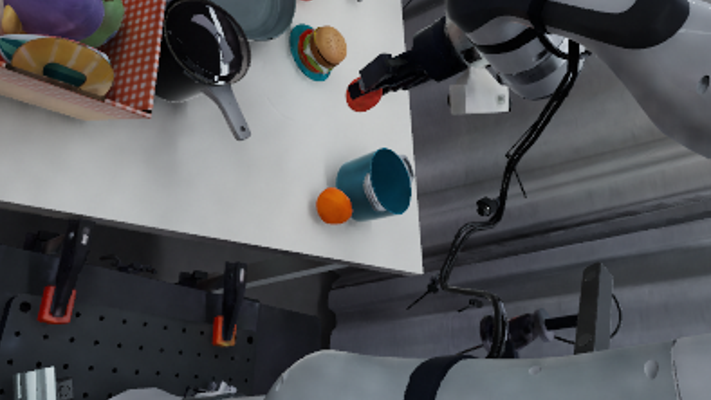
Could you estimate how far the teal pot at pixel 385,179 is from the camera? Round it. 101 centimetres.
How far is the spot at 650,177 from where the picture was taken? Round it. It's 133 centimetres away.
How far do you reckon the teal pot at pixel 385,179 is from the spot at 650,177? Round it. About 74 centimetres, straight-line.
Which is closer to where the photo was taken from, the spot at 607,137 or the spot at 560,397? The closer one is the spot at 560,397.
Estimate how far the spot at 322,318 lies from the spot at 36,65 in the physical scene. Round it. Somewhere around 156 centimetres.
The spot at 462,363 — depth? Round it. 36 centimetres.
